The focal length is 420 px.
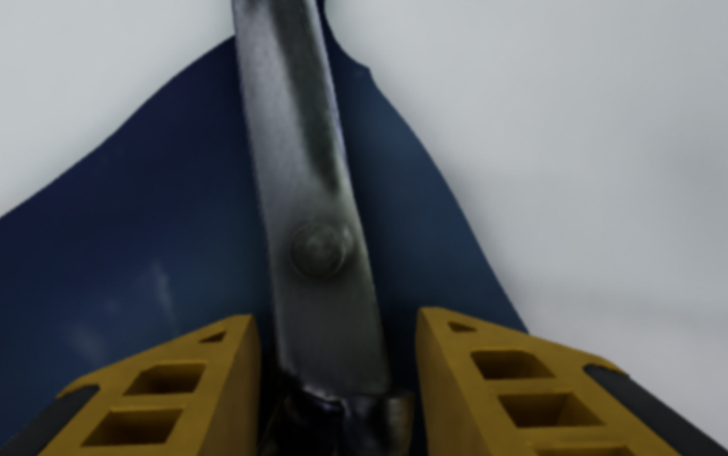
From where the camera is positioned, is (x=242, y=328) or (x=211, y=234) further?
(x=211, y=234)

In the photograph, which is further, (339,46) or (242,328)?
(339,46)

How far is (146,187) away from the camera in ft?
0.35

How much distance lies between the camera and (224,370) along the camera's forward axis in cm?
6.6

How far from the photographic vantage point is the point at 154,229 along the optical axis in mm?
108

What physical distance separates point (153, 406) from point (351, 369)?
0.04 metres

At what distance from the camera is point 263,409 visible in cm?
9.8

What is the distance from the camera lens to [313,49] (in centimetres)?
10.2

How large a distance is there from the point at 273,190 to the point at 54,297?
0.214 feet

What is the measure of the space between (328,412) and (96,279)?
6.9 centimetres

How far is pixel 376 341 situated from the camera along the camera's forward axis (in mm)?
89

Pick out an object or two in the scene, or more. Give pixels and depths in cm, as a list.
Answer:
- scissors [339, 443]: 8.6 cm

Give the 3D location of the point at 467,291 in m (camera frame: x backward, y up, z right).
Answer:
(-0.109, -0.016, 0.026)

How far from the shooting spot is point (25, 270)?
0.10 m

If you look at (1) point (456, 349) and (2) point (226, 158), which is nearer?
(1) point (456, 349)

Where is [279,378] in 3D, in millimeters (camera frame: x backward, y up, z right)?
(-88, -32, -18)

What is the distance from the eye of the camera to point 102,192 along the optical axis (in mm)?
104

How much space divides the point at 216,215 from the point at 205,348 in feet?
0.15
